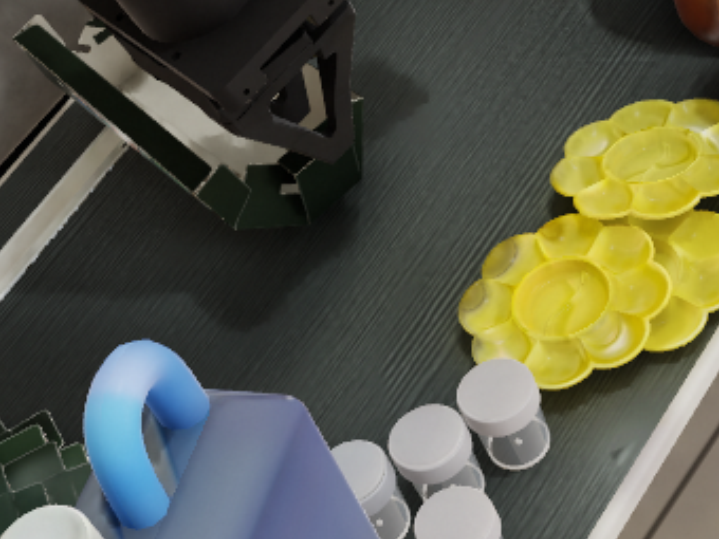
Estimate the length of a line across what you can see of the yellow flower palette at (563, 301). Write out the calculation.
True size ~ 7.7 cm
Edge pixels: (473, 339), (657, 262)
Size in pixels = sqrt((657 - 473)**2 + (339 - 262)**2) = 199 px
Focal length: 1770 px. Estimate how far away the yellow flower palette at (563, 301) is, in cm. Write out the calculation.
Distance = focal length * true size / size in pixels = 1770 * 7.7 / 199 = 68.5 cm
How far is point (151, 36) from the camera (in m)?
0.658
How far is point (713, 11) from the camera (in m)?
0.741
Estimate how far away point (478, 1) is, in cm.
83.3
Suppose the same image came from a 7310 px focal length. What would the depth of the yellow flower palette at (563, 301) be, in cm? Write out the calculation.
Distance = focal length * true size / size in pixels = 7310 * 7.7 / 199 = 282.8 cm
